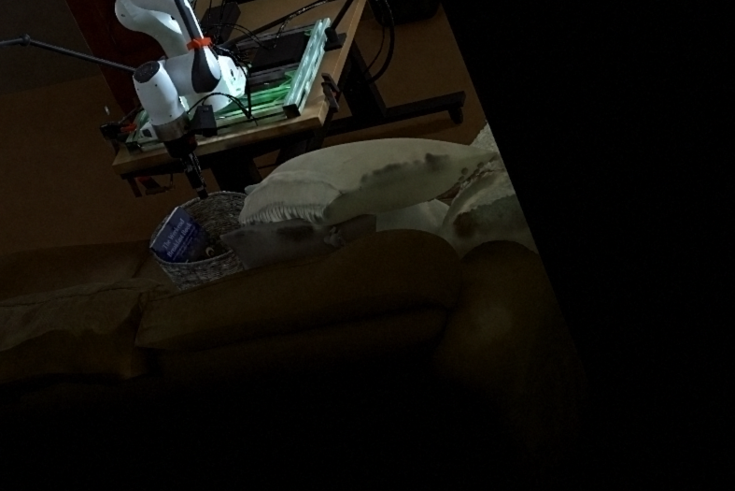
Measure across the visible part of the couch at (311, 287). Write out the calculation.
Physical size ~ 72.5 cm
Endpoints: (143, 313), (461, 265)
Size in pixels = sqrt((461 - 143)**2 + (313 - 265)**2) = 322 px
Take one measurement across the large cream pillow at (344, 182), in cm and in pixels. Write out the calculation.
Physical size ~ 59.2 cm
Endpoints: (243, 206), (485, 149)
Size in pixels = sqrt((485 - 243)**2 + (206 - 149)**2) = 249 px
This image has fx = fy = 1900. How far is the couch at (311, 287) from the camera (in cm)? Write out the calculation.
Depth = focal length * physical size / size in pixels = 1900 * 72.5 / 322 = 427.8 cm
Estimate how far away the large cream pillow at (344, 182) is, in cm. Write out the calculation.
Depth = focal length * physical size / size in pixels = 1900 * 59.2 / 249 = 451.7 cm
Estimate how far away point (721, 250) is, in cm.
332.3
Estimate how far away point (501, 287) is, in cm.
405.3
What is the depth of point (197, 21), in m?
4.546
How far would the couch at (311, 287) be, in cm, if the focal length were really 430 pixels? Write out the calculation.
Depth = focal length * physical size / size in pixels = 430 * 72.5 / 322 = 96.8 cm
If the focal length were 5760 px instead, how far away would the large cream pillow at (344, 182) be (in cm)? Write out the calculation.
Depth = focal length * physical size / size in pixels = 5760 * 59.2 / 249 = 1369.4 cm
